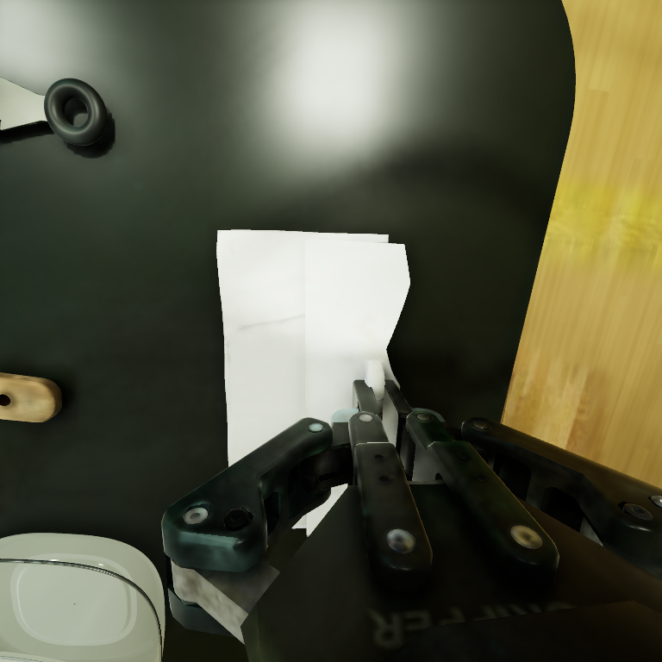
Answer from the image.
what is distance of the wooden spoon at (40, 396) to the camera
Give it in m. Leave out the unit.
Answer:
0.164
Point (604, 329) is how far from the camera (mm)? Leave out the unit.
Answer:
989
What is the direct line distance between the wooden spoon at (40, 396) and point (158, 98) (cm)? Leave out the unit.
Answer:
14.5
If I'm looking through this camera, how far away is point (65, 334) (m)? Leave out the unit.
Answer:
0.166
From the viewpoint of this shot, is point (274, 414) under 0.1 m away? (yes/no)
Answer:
no
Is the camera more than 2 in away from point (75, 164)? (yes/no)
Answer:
yes
